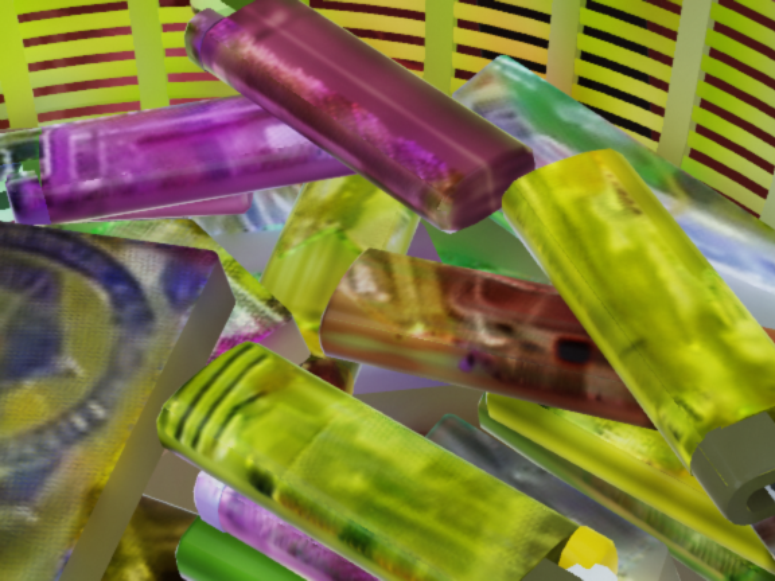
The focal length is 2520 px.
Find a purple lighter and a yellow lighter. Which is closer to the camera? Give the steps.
Purple lighter: at (346, 81), depth: about 42.6 cm
Yellow lighter: at (319, 474), depth: about 35.6 cm
Comparison: 35.6 < 42.6
Answer: yellow lighter
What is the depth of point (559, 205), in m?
0.39
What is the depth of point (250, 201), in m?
0.45
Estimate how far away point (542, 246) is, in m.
0.39
